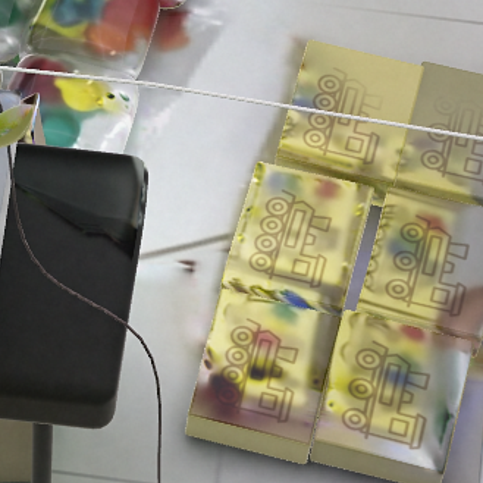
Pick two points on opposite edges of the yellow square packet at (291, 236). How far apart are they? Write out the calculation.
Physical size ≈ 12.9 cm
Opposite edges: (237, 223), (357, 253)
Apparent size = √((357 − 237)² + (253 − 223)²) = 124 px
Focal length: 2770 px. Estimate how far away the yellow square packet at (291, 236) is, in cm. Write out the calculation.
Depth = focal length × physical size ÷ apparent size = 2770 × 12.9 ÷ 124 = 288.2 cm
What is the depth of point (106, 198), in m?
2.512
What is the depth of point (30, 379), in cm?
243.1
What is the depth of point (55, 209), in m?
2.508
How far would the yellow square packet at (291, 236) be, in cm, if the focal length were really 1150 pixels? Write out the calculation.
Depth = focal length × physical size ÷ apparent size = 1150 × 12.9 ÷ 124 = 119.6 cm
